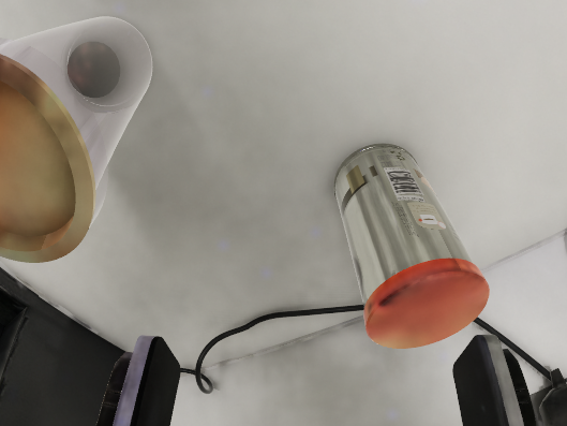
spatial distance the clear plastic tub at pixel (120, 73) to the silver canister at pixel (371, 200) (centimetres) = 16.4
direct distance the canister lid at pixel (441, 307)–point (136, 356) (centimetres) = 15.9
point (505, 237) depth value (centimetres) = 33.6
